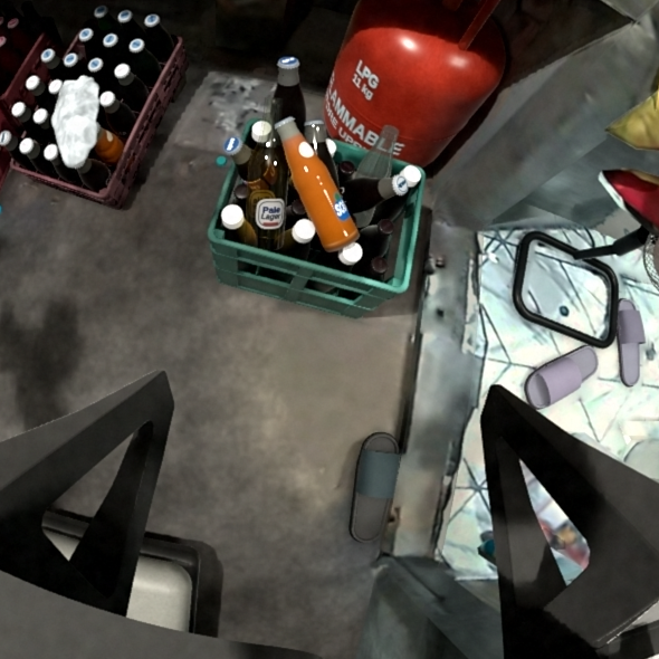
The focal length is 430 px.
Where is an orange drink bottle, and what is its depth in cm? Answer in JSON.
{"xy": [318, 191], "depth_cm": 57.4}
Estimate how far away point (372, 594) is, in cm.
75.2
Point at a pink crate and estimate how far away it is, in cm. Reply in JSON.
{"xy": [120, 191], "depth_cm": 79.8}
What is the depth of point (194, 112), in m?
0.927
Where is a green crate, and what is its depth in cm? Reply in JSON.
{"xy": [297, 295], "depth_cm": 80.7}
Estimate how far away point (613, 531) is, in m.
0.048
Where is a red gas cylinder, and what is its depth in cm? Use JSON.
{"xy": [421, 50], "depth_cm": 58.9}
